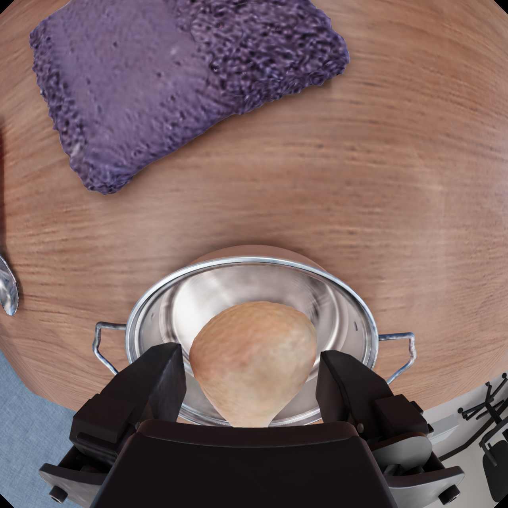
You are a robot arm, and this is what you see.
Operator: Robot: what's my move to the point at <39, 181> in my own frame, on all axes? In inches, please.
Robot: 4.3 to the left; 3.4 up; 0.2 forward
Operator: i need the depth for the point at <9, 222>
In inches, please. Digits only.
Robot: 3.6
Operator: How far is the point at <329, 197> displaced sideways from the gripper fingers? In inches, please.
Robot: 1.2 to the right
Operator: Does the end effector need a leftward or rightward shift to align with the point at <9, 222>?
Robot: left
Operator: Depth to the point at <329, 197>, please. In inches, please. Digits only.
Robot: 3.5
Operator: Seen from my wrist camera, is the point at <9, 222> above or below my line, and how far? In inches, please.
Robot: 2.7 up
